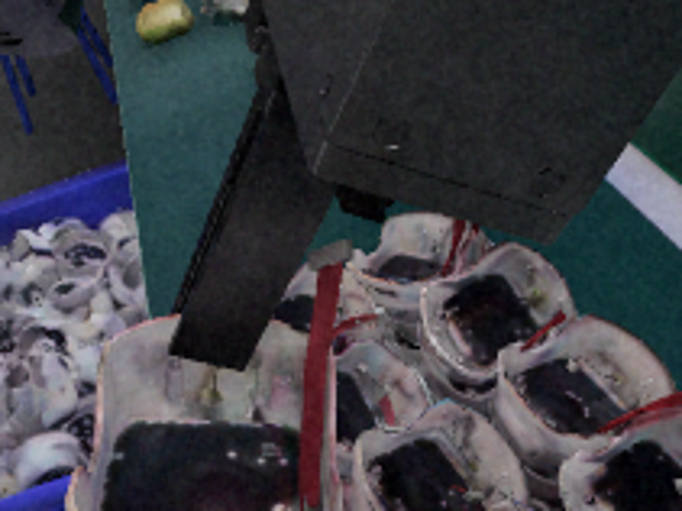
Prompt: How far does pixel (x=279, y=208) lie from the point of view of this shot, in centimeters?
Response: That's 20.8 cm.

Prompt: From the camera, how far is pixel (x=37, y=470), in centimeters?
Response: Its depth is about 76.5 cm.

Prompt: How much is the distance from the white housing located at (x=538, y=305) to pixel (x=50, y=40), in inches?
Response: Close to 13.6 in.

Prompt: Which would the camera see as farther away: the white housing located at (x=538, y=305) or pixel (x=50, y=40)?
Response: Probably the white housing located at (x=538, y=305).

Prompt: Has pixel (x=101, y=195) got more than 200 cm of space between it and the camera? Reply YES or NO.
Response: NO

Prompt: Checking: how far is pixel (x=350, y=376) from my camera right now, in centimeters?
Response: Estimated at 51.4 cm.

